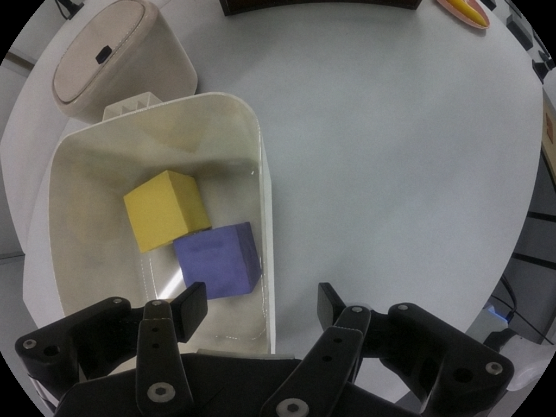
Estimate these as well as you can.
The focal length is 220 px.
Which is the closer of the two, the purple cube @ [222, 266] or the point at [226, 311]?
the purple cube @ [222, 266]
farther from camera: the point at [146, 88] or the point at [147, 157]?
the point at [147, 157]
how much deeper in the frame is the yellow block @ [174, 210] than the point at [387, 329]
4.2 in
The point at [400, 197] or the point at [245, 271], farther from camera?
the point at [400, 197]
What's the range from the camera to the point at [283, 229]?
9.2 in
I want to know how far the yellow block @ [174, 210] is from the point at [226, 311].
5.5 in
